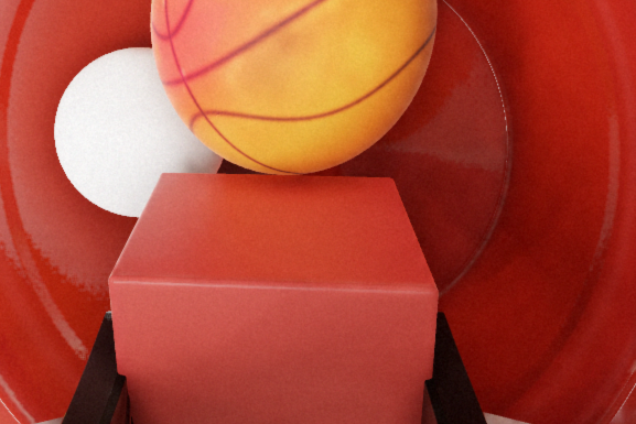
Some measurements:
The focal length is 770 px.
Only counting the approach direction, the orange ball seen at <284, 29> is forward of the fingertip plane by 0.9 cm.
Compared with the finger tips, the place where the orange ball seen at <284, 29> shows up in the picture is higher.
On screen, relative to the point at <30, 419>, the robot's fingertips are higher.
